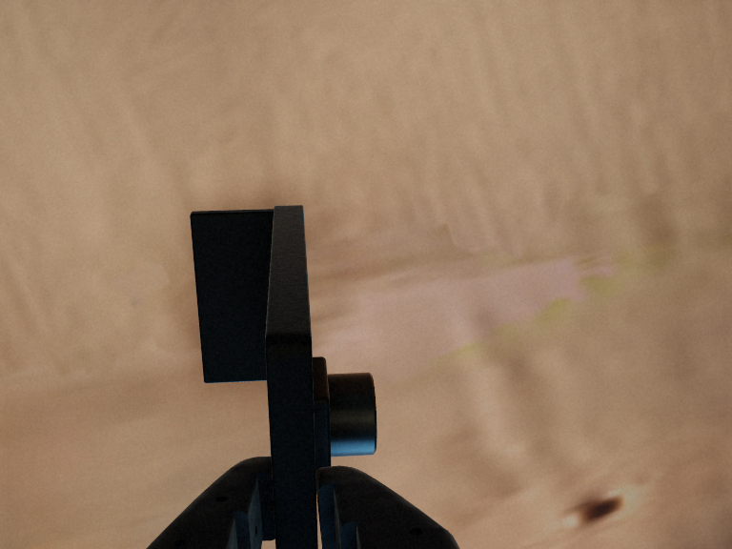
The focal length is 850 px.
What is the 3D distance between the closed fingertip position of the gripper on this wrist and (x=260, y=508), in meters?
0.018

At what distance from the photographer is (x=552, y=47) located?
19.0cm

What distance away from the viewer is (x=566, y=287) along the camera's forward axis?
0.681 feet

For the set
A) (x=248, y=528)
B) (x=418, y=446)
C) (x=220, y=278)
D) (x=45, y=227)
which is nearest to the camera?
(x=248, y=528)

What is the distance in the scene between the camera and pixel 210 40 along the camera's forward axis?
0.612ft

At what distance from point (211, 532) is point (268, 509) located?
1.7 centimetres

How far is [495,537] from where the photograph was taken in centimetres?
22.9

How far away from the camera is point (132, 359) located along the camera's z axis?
20.9 centimetres

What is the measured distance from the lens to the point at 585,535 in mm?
230

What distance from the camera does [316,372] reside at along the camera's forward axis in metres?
0.135

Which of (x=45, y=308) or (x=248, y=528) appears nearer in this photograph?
(x=248, y=528)

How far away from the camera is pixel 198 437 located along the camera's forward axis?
21.6cm

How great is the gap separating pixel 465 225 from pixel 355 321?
3.6 centimetres

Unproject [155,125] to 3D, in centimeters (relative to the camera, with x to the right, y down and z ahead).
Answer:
(-4.8, -3.4, 19.2)

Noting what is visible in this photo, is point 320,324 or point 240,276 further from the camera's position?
point 320,324

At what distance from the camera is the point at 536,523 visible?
0.228 metres

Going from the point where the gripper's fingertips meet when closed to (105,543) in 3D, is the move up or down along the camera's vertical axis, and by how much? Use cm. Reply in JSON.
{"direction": "down", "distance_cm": 4.2}

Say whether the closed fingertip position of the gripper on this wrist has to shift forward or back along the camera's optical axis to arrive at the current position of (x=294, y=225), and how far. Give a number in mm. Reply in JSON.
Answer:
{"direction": "forward", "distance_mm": 30}

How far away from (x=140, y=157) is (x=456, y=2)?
0.079 m

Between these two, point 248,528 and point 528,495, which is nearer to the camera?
point 248,528

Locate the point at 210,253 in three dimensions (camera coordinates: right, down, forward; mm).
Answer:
(-32, -4, 174)

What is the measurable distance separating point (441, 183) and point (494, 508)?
90 millimetres

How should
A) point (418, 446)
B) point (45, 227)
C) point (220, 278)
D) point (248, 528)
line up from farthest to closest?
point (418, 446)
point (45, 227)
point (220, 278)
point (248, 528)

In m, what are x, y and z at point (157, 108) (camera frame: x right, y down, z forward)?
(-0.047, -0.037, 0.190)

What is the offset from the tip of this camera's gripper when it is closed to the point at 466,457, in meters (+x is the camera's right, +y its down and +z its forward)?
(0.026, 0.018, 0.092)

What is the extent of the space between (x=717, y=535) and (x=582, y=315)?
0.077 meters
